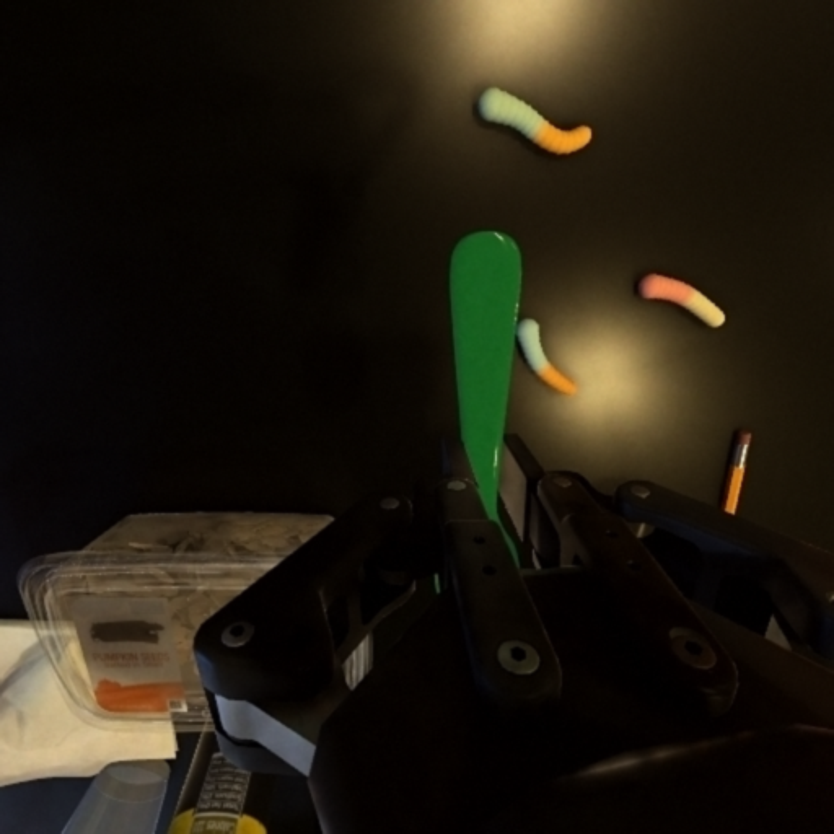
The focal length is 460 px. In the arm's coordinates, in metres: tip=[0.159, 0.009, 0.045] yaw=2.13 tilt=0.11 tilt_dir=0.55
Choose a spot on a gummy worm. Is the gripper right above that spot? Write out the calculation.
Gummy worm: at (492, 106)
Going straight down, the gripper lands at: (446, 359)
Offset right in the picture ≈ 0.016 m
Offset up in the picture ≈ 0.120 m
Picture right, in the arm's axes = (cos(yaw), sin(yaw)) = (cos(2.13), sin(2.13)) = (-0.531, 0.848)
Picture up, in the arm's axes = (-sin(yaw), cos(yaw)) = (-0.848, -0.531)
Move = offset right × picture right + offset up × picture up = 0.016 × (-0.531, 0.848) + 0.120 × (-0.848, -0.531) = (-0.110, -0.050) m
Goal = tip + move = (0.159, 0.009) + (-0.110, -0.050) = (0.049, -0.041) m
Length of the move = √((-0.110)² + (-0.050)²) = 0.121 m
Lined up (within 0.02 m)? 0.121 ≥ 0.02, so no
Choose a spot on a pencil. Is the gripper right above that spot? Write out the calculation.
Pencil: at (737, 469)
Going straight down, the gripper lands at: (446, 359)
Offset right in the picture ≈ 0.191 m
Offset up in the picture ≈ -0.078 m
Picture right, in the arm's axes = (cos(yaw), sin(yaw)) = (cos(2.13), sin(2.13)) = (-0.531, 0.848)
Picture up, in the arm's axes = (-sin(yaw), cos(yaw)) = (-0.848, -0.531)
Move = offset right × picture right + offset up × picture up = 0.191 × (-0.531, 0.848) + (-0.078) × (-0.848, -0.531) = (-0.035, 0.203) m
Goal = tip + move = (0.159, 0.009) + (-0.035, 0.203) = (0.124, 0.212) m
Length of the move = √((-0.035)² + 0.203²) = 0.206 m
Lined up (within 0.02 m)? 0.206 ≥ 0.02, so no
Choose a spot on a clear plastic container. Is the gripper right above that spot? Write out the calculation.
Clear plastic container: at (210, 528)
Going straight down, the gripper lands at: (446, 359)
Offset right in the picture ≈ -0.145 m
Offset up in the picture ≈ -0.097 m
Picture right, in the arm's axes = (cos(yaw), sin(yaw)) = (cos(2.13), sin(2.13)) = (-0.531, 0.848)
Picture up, in the arm's axes = (-sin(yaw), cos(yaw)) = (-0.848, -0.531)
Move = offset right × picture right + offset up × picture up = -0.145 × (-0.531, 0.848) + (-0.097) × (-0.848, -0.531) = (0.159, -0.071) m
Goal = tip + move = (0.159, 0.009) + (0.159, -0.071) = (0.318, -0.062) m
Length of the move = √(0.159² + (-0.071)²) = 0.174 m
Lined up (within 0.02 m)? 0.174 ≥ 0.02, so no
